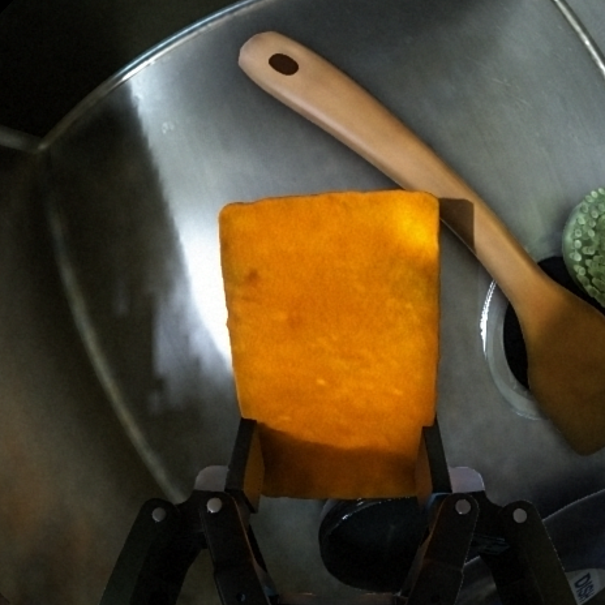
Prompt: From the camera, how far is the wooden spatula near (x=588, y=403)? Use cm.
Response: Approx. 13.6 cm.

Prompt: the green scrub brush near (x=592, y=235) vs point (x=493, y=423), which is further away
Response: Point (x=493, y=423).

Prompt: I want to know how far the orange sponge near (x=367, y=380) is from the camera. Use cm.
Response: Approx. 10.4 cm.

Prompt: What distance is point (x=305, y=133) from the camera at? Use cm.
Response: Approx. 15.3 cm.

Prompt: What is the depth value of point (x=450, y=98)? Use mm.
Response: Approx. 140 mm.

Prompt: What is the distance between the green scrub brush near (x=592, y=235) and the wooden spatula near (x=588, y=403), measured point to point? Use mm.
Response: Approx. 105 mm.

